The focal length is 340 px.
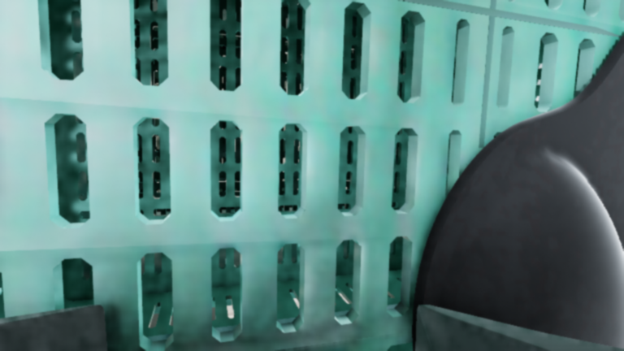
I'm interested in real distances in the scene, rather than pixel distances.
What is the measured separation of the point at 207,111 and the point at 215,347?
0.060 meters

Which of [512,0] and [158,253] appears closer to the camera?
[512,0]

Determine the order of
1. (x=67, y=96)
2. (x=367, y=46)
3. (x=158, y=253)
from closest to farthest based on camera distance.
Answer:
(x=67, y=96)
(x=367, y=46)
(x=158, y=253)

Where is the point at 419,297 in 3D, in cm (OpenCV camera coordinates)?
(3.1, 3.6, 10.1)

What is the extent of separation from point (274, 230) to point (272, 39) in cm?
4.9

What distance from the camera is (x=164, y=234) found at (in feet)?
0.271

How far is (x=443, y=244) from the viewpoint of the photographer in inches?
3.93

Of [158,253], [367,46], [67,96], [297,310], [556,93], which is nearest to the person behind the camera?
[67,96]

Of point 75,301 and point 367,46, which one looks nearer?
point 367,46

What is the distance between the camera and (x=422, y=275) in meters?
0.100

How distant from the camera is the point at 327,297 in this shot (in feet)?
0.321

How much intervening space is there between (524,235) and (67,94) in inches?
4.63

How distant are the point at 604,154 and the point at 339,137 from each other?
93 millimetres

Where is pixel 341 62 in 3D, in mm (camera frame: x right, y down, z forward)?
(8, -30, 91)

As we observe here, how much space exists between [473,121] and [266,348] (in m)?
0.090

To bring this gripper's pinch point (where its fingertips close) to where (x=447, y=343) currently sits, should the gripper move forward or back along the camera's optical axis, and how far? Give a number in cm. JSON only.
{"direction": "back", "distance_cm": 1.8}

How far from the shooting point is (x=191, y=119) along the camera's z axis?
0.082m

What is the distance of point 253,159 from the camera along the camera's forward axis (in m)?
0.087

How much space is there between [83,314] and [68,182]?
0.269 m

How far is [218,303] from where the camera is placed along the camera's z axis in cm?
30.1

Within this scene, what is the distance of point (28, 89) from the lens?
7.2cm

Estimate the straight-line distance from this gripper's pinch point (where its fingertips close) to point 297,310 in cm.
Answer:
22.9

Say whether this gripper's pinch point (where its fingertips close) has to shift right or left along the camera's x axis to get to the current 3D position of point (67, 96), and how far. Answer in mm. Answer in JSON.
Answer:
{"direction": "left", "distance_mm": 41}

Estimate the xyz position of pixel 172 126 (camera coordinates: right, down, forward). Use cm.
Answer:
(-3.3, -1.2, 8.1)

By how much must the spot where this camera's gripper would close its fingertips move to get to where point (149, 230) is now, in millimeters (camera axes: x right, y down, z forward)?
(-27, -23, 4)

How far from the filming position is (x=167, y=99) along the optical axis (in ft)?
0.262
